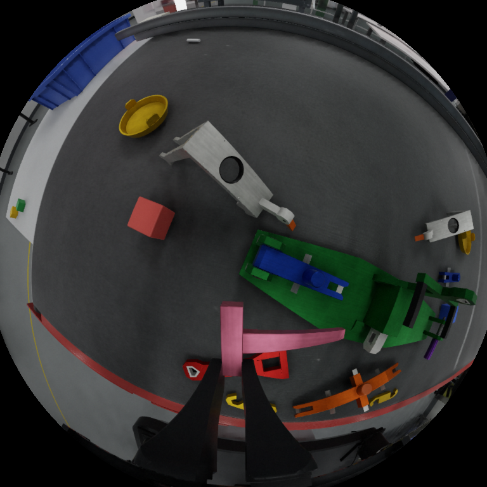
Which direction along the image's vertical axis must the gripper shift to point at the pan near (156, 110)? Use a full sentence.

Per the wrist feed, pointing the jaws at the pan near (156, 110) needs a move up.

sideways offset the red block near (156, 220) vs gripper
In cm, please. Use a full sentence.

With respect to the gripper tips, the lateral displacement of the red block near (156, 220) is 8.2 centimetres left.

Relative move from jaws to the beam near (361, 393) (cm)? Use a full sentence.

For the jaws to reach the beam near (361, 393), they need to travel 16.3 centimetres right, 13.2 centimetres down and 1.1 centimetres forward.

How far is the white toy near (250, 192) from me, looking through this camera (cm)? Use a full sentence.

The depth of the white toy near (250, 192) is 17.0 centimetres.

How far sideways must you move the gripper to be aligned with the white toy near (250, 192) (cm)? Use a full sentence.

Centering the tool tip on the white toy near (250, 192) calls for a sideways translation of 1.4 centimetres right.

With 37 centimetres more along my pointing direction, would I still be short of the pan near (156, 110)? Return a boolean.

false

